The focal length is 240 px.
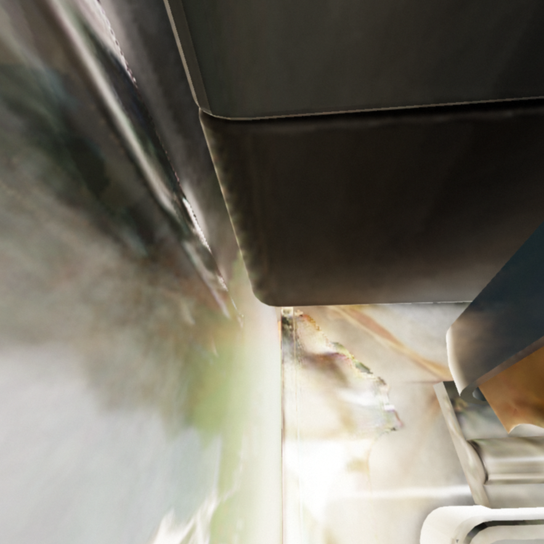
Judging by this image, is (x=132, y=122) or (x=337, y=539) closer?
(x=132, y=122)

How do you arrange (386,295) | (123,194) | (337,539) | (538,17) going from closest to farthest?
(538,17) < (123,194) < (337,539) < (386,295)

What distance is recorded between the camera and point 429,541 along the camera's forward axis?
0.10 m

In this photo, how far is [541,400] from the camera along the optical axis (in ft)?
0.22

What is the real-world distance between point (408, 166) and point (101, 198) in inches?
4.21

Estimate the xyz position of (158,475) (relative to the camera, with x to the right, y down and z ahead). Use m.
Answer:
(-0.047, 0.086, 0.109)

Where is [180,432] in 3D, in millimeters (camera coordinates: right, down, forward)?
(-46, 81, 130)

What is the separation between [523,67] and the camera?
0.207 ft

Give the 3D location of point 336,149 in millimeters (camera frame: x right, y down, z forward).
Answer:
(23, -44, 84)

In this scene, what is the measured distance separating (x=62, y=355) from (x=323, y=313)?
15.1 centimetres

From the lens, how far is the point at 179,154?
5.29 inches

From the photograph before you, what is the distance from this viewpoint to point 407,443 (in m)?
0.14

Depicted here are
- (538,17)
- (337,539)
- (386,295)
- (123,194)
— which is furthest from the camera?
(386,295)

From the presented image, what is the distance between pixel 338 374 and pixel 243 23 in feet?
0.56

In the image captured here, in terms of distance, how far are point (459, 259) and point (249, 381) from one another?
270mm

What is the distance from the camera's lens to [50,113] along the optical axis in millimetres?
62

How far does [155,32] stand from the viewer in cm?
11.2

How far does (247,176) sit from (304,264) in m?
0.06

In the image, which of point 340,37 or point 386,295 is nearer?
point 340,37

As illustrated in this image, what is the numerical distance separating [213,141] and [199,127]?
9.7 cm

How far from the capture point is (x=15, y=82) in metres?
0.05

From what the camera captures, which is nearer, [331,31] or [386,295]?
[331,31]

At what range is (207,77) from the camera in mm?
70
